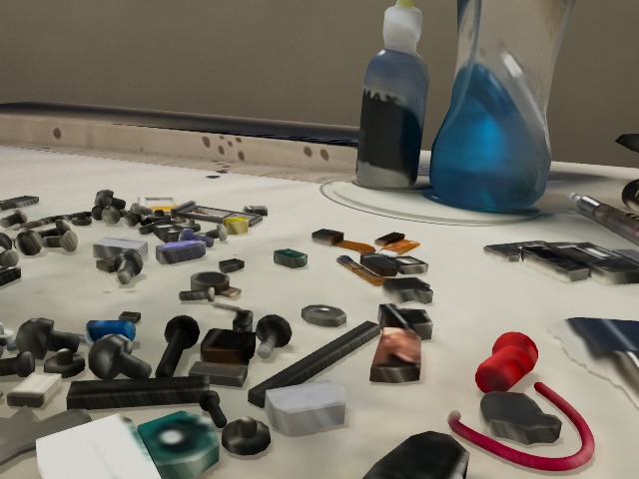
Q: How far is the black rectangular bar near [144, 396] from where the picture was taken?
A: The depth is 10.0 cm.
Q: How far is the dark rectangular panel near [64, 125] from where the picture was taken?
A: The depth is 36.1 cm.
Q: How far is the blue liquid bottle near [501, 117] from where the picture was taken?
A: The depth is 26.1 cm.
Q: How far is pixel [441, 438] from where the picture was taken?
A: The depth is 8.9 cm.
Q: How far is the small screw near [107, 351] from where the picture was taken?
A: The depth is 10.5 cm.
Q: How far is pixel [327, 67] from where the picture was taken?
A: The depth is 64.2 cm.
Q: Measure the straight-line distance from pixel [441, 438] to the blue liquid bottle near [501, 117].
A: They're about 20.2 cm apart.
